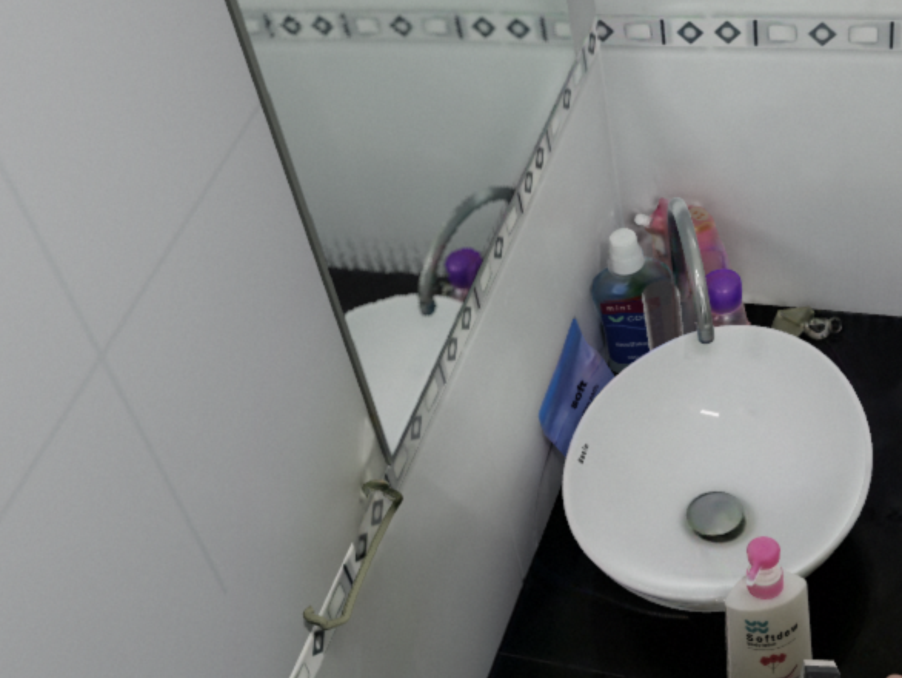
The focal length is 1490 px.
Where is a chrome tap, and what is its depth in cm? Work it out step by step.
Pixel: (679, 250)
Edge pixels: (674, 197), (701, 343)
Size in pixels = √((701 - 674)² + (343 - 197)²) = 148 px
True size ≈ 17.5 cm
Depth = focal length · true size / size in pixels = 1490 · 17.5 / 148 = 176.2 cm
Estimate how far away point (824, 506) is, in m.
1.72
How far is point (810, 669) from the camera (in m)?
1.36
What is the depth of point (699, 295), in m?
1.68
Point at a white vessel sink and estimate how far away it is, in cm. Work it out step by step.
Pixel: (784, 472)
Edge pixels: (569, 527), (863, 408)
Size in pixels = √((863 - 569)² + (527 - 408)²) = 317 px
True size ≈ 36.1 cm
Depth = focal length · true size / size in pixels = 1490 · 36.1 / 317 = 169.7 cm
